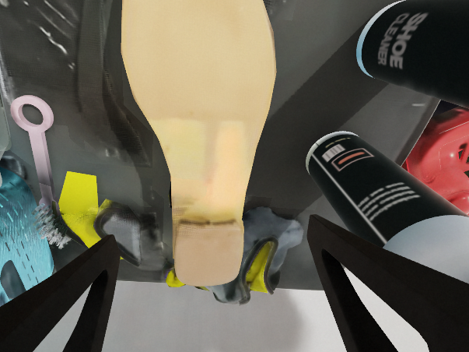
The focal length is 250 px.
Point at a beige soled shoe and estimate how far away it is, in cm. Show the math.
Pixel: (196, 96)
Edges: (144, 113), (267, 113)
Span in the image = 267 - 144 = 123 px
Actual span ~ 7.7 cm
Depth = focal length * actual span / span in the image = 250 * 7.7 / 123 = 15.7 cm
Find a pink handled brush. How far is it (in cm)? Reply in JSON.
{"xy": [43, 106], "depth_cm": 19.9}
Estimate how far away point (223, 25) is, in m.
0.14
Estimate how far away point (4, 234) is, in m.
0.20
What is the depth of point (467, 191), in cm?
22.3
